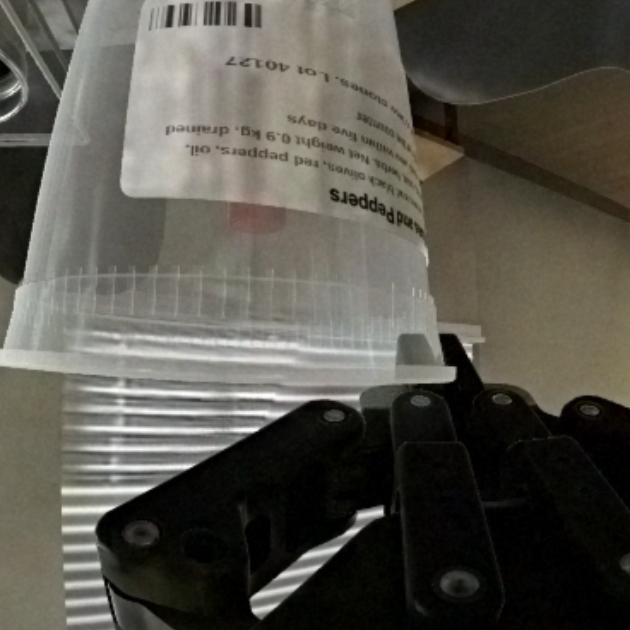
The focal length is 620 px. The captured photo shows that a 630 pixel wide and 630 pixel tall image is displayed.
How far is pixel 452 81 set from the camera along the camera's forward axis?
1.03 meters

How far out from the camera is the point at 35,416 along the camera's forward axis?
128.6cm

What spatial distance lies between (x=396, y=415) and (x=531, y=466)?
31 mm

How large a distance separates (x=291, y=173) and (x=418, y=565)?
72 mm

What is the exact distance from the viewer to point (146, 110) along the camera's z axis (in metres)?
0.11

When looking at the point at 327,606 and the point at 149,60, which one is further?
the point at 149,60

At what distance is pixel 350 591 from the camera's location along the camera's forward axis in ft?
0.26

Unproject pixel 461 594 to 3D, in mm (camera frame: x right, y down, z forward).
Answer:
(18, 34, 69)

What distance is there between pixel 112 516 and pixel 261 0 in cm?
10.4

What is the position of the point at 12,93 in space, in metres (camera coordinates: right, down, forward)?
(-0.139, -0.098, 0.246)

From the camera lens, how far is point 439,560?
75 mm

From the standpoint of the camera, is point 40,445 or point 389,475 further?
point 40,445

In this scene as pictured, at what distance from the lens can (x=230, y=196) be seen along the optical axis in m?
0.11

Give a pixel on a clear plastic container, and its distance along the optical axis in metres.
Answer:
(235, 60), 0.115 metres

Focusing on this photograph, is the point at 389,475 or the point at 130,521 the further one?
the point at 389,475

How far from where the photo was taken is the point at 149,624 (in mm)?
82

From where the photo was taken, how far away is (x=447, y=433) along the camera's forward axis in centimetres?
11.3

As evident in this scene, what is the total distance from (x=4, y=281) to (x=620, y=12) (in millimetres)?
1320
